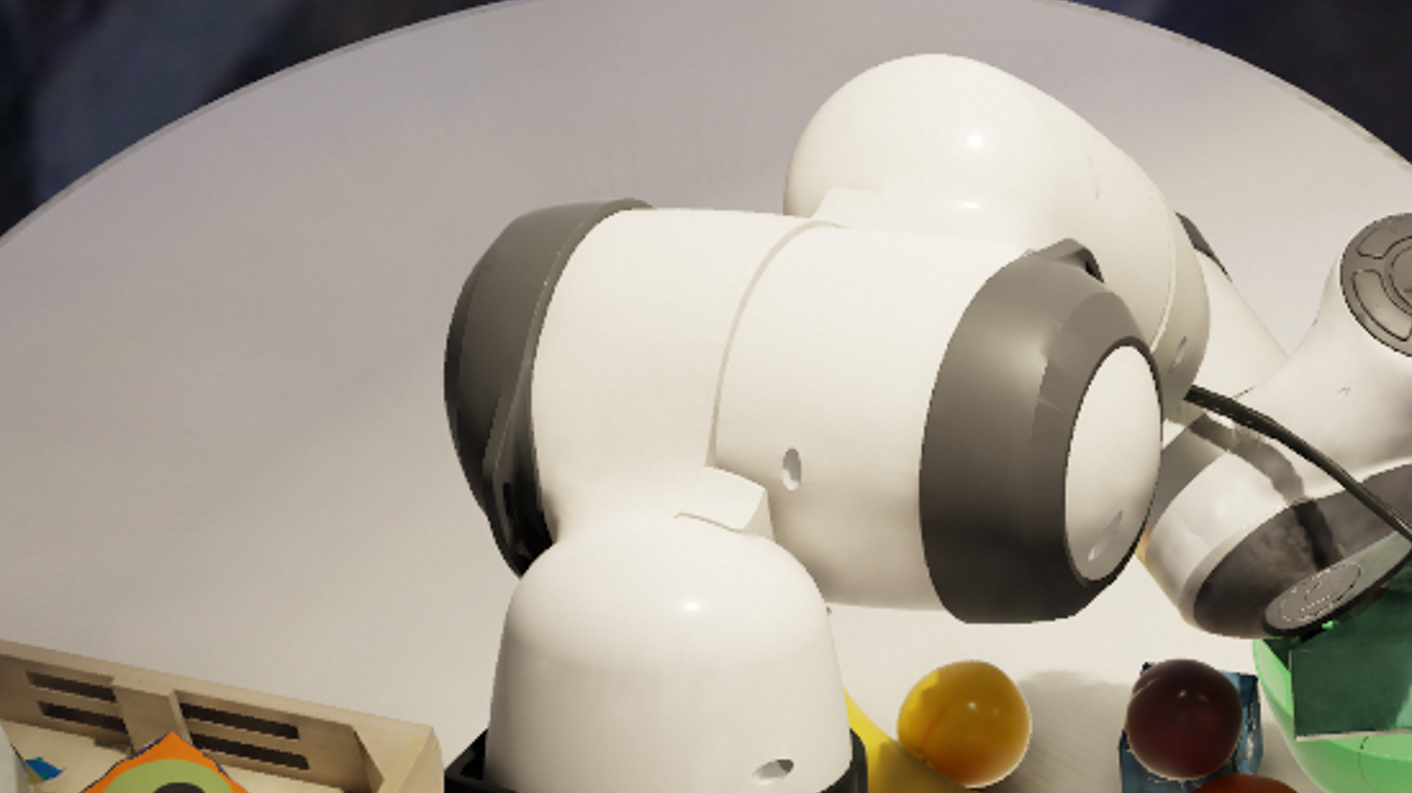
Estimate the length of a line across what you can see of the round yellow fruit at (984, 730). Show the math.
Physical size: about 6.0 cm
Endpoints: (914, 683), (1023, 756)
Size in the image = sqrt((1023 - 914)^2 + (756 - 683)^2) = 131 px
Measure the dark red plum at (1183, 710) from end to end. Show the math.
Physical size: about 5.4 cm
Endpoints: (1183, 657), (1183, 780)
Size in the image = 780 - 657 = 123 px
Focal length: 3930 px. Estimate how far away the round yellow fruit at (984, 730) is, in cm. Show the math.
Depth = focal length * physical size / size in the image = 3930 * 6.0 / 131 = 180.0 cm
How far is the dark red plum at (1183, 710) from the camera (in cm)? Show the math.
Depth = focal length * physical size / size in the image = 3930 * 5.4 / 123 = 172.5 cm
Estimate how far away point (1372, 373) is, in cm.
148.0
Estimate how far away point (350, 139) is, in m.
2.15
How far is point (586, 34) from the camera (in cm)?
220.6
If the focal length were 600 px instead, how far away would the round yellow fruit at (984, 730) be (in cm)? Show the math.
Depth = focal length * physical size / size in the image = 600 * 6.0 / 131 = 27.5 cm
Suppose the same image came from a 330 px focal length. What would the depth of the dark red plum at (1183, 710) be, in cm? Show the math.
Depth = focal length * physical size / size in the image = 330 * 5.4 / 123 = 14.5 cm
